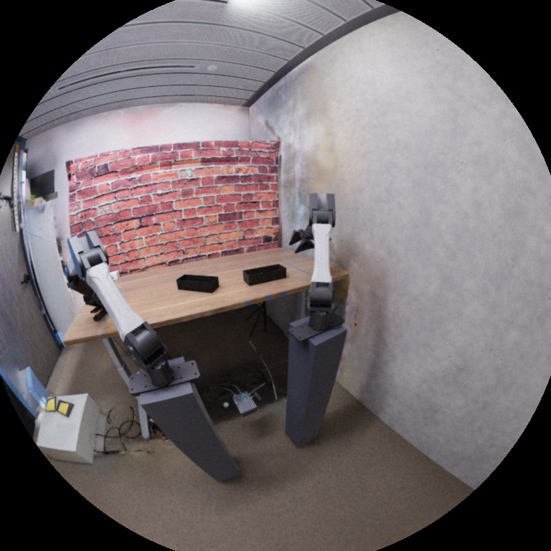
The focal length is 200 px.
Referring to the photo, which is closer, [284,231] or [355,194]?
[355,194]

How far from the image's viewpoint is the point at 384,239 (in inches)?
34.27

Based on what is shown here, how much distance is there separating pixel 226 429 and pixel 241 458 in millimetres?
233

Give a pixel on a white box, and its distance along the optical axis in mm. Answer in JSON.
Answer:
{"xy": [84, 400], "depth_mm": 754}

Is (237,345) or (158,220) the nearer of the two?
(158,220)

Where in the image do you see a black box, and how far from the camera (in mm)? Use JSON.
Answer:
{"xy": [198, 286], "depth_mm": 893}

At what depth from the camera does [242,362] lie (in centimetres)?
159.2

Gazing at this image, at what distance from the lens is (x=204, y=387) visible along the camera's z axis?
1309 millimetres

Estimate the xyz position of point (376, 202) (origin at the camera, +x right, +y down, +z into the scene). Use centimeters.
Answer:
(49.6, -35.8, 86.5)

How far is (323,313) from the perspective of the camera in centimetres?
60.3

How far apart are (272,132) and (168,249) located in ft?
4.390

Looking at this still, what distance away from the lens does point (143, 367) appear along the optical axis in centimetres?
34.9

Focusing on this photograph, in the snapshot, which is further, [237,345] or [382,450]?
[237,345]

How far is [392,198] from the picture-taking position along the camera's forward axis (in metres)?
0.778

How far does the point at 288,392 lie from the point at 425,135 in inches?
50.16

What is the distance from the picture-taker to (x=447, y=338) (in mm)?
626

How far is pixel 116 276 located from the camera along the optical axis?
1043 millimetres

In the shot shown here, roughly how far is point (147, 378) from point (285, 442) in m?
0.975

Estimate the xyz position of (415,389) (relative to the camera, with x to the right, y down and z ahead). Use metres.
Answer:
(0.742, 0.608, 0.772)
